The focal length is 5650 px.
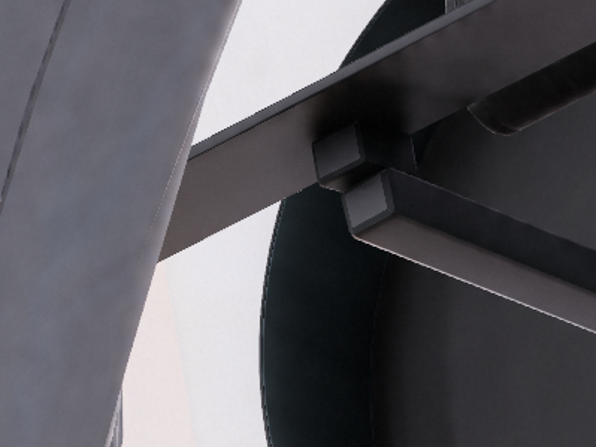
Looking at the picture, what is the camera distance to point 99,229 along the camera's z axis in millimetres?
549

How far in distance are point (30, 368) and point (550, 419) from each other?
0.474 m

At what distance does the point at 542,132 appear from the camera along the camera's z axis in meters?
1.038

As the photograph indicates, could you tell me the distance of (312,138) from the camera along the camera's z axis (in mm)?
815

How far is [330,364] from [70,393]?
1.612 feet

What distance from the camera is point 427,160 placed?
41.63 inches

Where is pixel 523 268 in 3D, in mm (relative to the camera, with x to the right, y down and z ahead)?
(33, 7, 828)

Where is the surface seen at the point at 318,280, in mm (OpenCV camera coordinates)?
(4, 11, 1045)

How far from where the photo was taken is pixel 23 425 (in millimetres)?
552

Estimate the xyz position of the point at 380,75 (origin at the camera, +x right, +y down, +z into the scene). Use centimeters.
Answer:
(1.2, -2.1, 79.8)

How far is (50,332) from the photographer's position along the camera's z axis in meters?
0.550

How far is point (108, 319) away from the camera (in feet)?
1.820

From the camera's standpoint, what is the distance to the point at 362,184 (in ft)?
2.668

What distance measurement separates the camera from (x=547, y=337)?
102.4 centimetres
